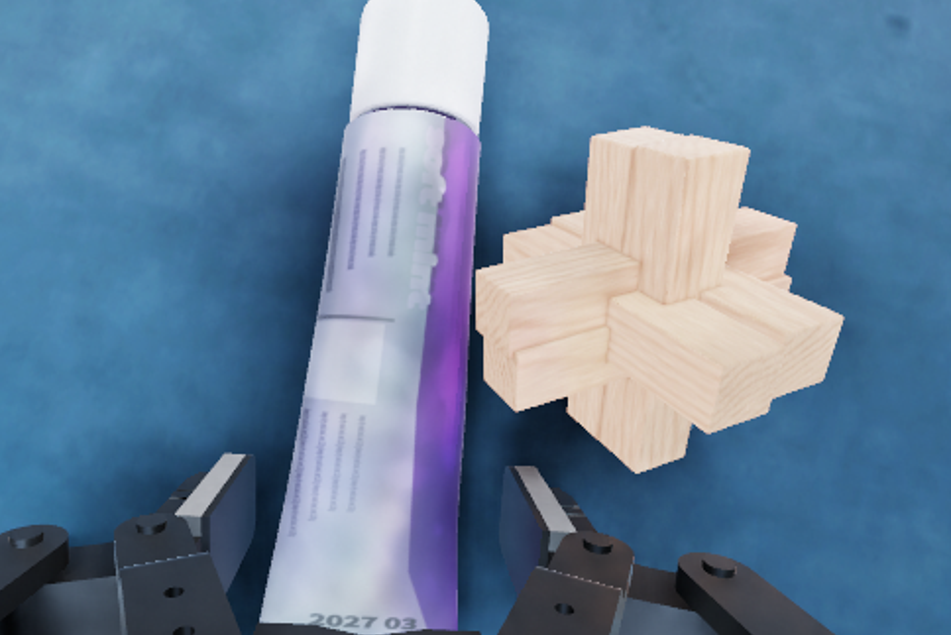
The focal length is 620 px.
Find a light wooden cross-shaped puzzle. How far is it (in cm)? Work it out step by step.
Position in the image: (612, 293)
Endpoints: (483, 376), (783, 220)
Apparent span = √((783 − 483)² + (376 − 220)²) = 338 px
Real span ≈ 7.2 cm
Distance from the camera = focal length × real span ÷ apparent span = 620 × 7.2 ÷ 338 = 13.2 cm
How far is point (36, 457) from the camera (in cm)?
16.4
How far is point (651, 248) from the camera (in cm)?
11.8
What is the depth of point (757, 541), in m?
0.16
